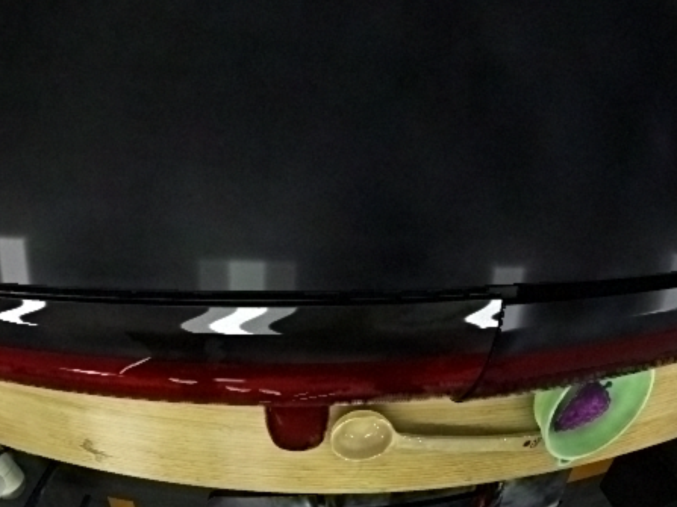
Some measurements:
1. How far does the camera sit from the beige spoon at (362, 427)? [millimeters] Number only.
435
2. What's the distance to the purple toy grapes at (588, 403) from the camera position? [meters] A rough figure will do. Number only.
0.42
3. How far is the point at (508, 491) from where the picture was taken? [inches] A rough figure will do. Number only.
24
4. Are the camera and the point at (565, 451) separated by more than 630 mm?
No.
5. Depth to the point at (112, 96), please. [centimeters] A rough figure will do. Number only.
5
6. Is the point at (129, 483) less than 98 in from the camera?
Yes.
